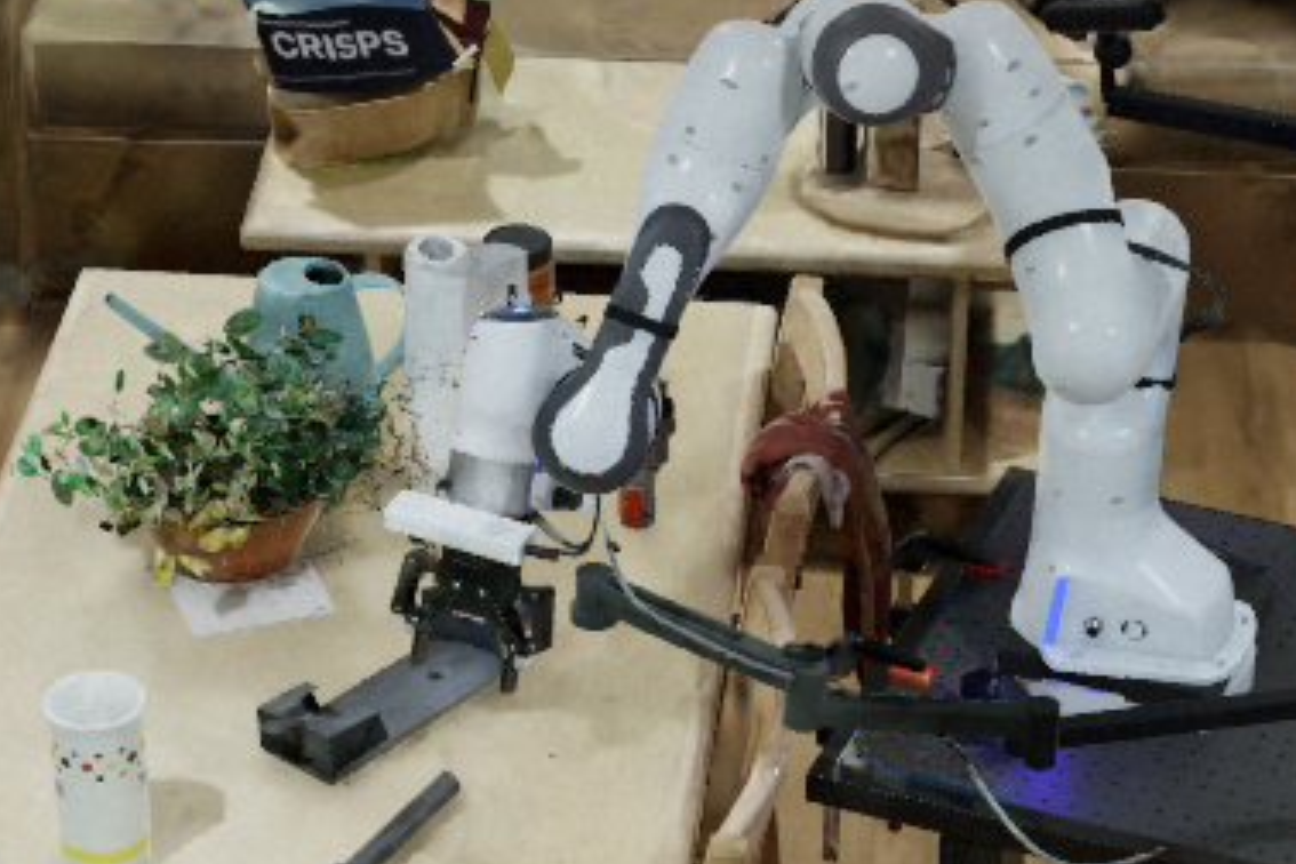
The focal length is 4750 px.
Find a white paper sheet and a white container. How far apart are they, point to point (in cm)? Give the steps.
White paper sheet: pixel (214, 618), depth ≈ 457.5 cm
White container: pixel (101, 752), depth ≈ 414.0 cm
Offset in the image plane ≈ 14.9 cm
Depth offset = 457.5 - 414.0 = 43.5 cm
Distance = sqrt(offset in the image plane^2 + depth offset^2) = sqrt(14.9^2 + 43.5^2) = 46.0 cm
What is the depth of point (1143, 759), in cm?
429.2
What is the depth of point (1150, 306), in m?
4.127
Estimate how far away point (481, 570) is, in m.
4.252
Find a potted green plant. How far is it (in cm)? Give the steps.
Location: (180, 478)
Edge pixels: (140, 350), (301, 544)
Size in pixels = sqrt((301 - 140)^2 + (544 - 350)^2) = 252 px
Real size ≈ 24.9 cm
Depth = focal length * real size / size in pixels = 4750 * 24.9 / 252 = 469.3 cm
